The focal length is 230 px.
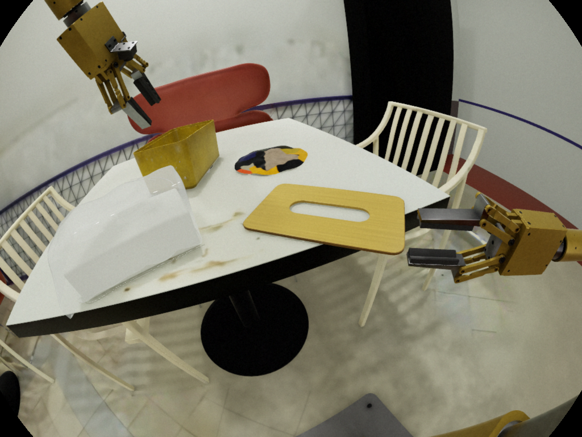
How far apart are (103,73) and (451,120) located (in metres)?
0.98

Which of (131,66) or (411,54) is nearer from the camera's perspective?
(131,66)

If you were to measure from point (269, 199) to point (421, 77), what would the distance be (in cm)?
193.2

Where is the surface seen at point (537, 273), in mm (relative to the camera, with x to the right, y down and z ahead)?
(355, 80, 192)

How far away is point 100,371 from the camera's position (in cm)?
51.8

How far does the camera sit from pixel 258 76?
2.736 feet

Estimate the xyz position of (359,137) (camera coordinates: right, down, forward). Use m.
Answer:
(0.553, -0.650, 1.751)

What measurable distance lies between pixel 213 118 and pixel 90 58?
2.410 ft

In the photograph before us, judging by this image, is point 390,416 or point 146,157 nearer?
point 146,157

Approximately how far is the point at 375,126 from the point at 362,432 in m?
1.79

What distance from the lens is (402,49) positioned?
1281 millimetres

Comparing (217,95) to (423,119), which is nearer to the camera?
(217,95)

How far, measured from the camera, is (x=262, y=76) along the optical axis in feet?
2.76

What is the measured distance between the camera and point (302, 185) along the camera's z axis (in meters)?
0.38

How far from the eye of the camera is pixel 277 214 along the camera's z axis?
316 millimetres

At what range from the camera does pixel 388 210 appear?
297mm

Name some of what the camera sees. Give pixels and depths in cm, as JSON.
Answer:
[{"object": "plastic wrapper", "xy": [129, 230], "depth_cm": 21.1}, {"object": "slatted chair", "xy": [46, 233], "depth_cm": 50.0}, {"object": "tissue box lid", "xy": [343, 234], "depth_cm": 26.8}]

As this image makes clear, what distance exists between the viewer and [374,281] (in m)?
0.73
